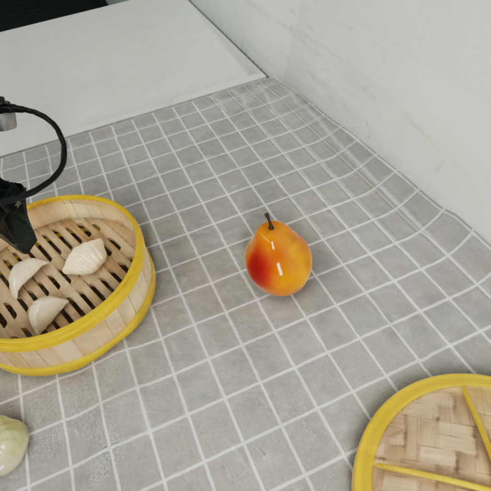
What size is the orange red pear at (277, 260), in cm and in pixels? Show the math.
Physical span ≈ 7.8 cm
Edge pixels: (248, 241), (307, 279)
Span in pixels = √((307 − 248)² + (279 − 241)²) = 70 px
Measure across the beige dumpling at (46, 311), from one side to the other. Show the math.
Physical span ≈ 2.8 cm
Edge pixels: (34, 301), (54, 318)
Span in pixels = √((54 − 34)² + (318 − 301)²) = 26 px
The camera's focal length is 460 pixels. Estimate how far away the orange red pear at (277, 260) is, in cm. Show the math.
Depth = focal length × physical span / span in pixels = 460 × 7.8 / 70 = 51.3 cm
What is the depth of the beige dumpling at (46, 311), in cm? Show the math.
Depth = focal length × physical span / span in pixels = 460 × 2.8 / 26 = 49.5 cm
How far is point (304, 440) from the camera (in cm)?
42.0
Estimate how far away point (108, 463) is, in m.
0.420
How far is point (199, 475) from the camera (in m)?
0.408
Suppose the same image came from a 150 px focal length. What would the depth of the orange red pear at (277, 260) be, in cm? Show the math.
Depth = focal length × physical span / span in pixels = 150 × 7.8 / 70 = 16.7 cm
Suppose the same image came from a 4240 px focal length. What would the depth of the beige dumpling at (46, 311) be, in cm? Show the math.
Depth = focal length × physical span / span in pixels = 4240 × 2.8 / 26 = 456.6 cm
